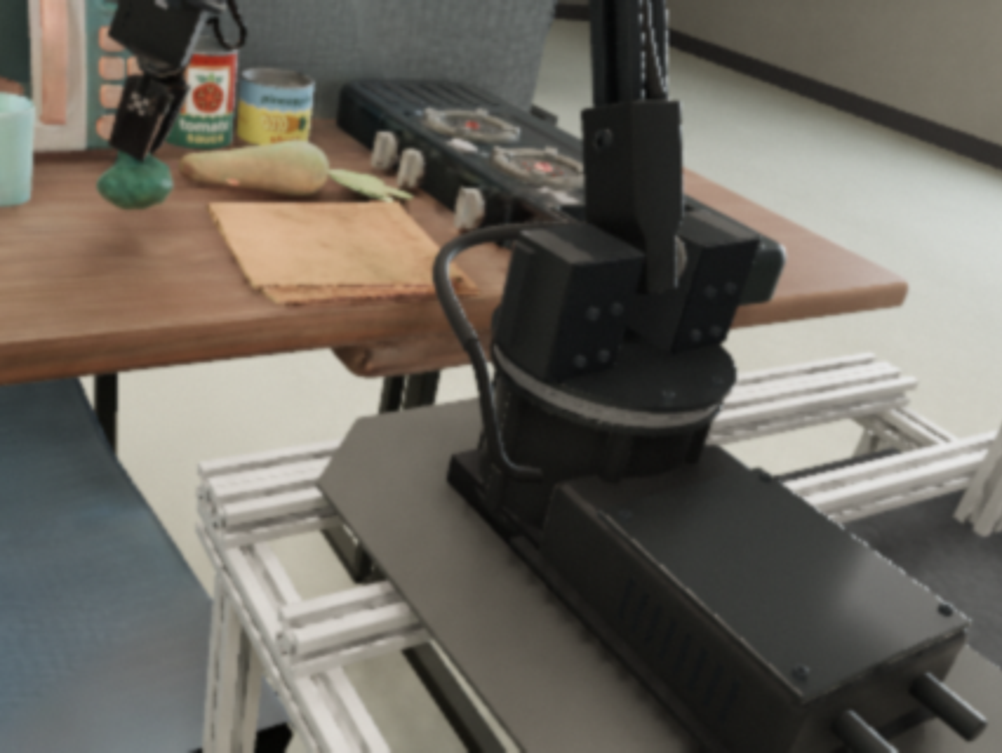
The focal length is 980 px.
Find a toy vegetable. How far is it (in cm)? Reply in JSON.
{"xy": [269, 161], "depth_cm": 77.6}
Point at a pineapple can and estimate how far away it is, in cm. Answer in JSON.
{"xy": [276, 118], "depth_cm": 88.5}
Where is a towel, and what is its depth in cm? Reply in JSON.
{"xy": [271, 236], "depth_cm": 69.8}
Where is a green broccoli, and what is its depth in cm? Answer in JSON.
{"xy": [125, 180], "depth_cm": 63.6}
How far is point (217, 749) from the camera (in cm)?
47.2
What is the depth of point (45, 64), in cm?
73.4
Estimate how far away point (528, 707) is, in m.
0.327
